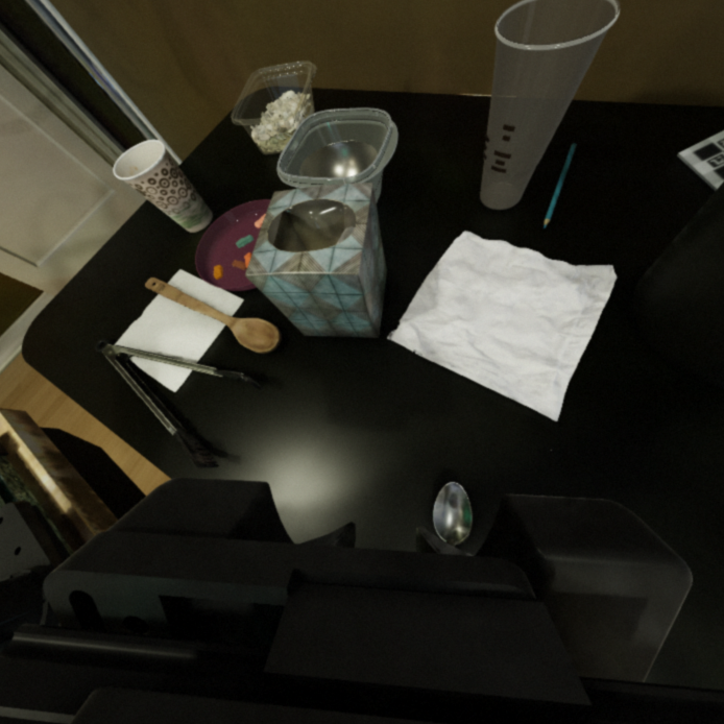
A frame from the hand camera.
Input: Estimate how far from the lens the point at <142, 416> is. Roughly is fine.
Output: Depth: 38 cm.
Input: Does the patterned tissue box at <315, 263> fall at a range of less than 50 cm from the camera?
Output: Yes.
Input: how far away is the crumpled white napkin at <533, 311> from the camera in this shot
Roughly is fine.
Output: Somewhere near 30 cm.
